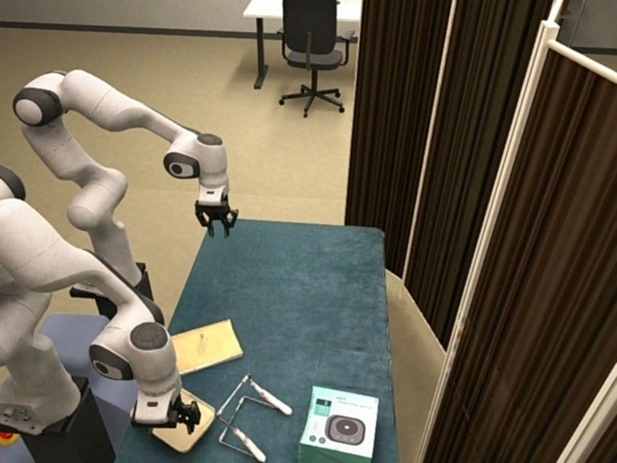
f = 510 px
Depth estimate for the white folding stand at pixel <261, 457>, please. (in metres)
1.27 metres.

Looking at this photo, is the beige notebook at pixel <220, 346> or point <83, 276> farther from where the picture was taken?
The beige notebook at pixel <220, 346>.

From where this photo was taken, how far away is point <124, 192>? (in metres)
1.63 metres.

Pick the farther one: point <188, 423> or point <124, 234>.
Point <124, 234>.

What is the depth value of point <115, 273>? (in metres)
1.07 metres.

Work out how far point <177, 161> is from the camera's viewpoint. (in metres)
1.43 metres.

Please tell me the depth of point <104, 441> as seen from the camera. (in metres)
1.56 metres.

